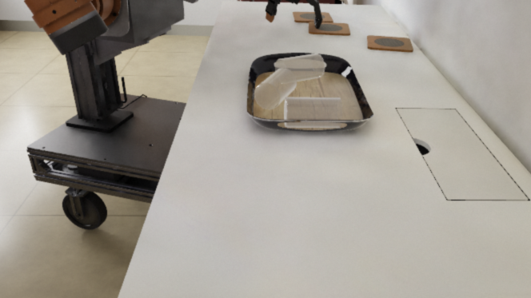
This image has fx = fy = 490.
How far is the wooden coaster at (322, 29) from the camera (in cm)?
176.9
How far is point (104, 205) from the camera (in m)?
1.873
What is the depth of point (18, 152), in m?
2.431
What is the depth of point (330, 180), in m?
0.897
